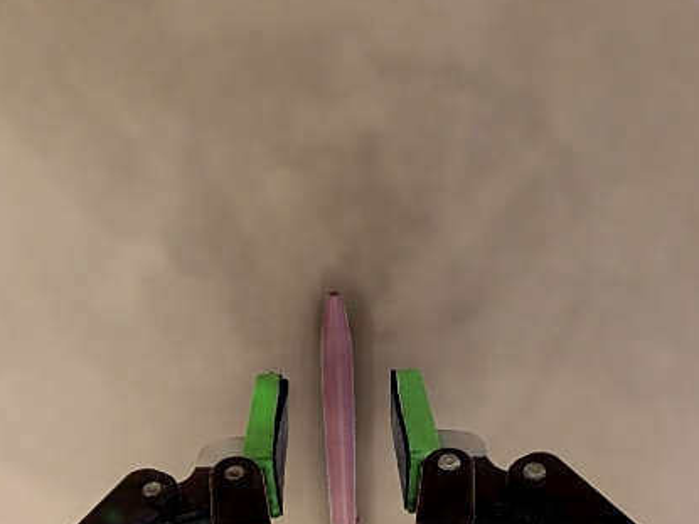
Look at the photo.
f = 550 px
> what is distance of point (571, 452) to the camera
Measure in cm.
The z-distance from the camera to point (571, 452) is 20.3 cm.
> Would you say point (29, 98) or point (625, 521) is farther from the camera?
Of the pair point (29, 98) and point (625, 521), the one farther out is point (29, 98).
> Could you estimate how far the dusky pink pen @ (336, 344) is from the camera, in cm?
The distance from the camera to the dusky pink pen @ (336, 344) is 16.6 cm.
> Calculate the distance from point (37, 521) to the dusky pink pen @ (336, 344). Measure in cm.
The 3D distance between point (37, 521) and the dusky pink pen @ (336, 344) comes to 17.8 cm.
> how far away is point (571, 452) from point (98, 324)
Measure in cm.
The segment joining point (98, 324) and point (571, 452) has a length of 18.7 cm.
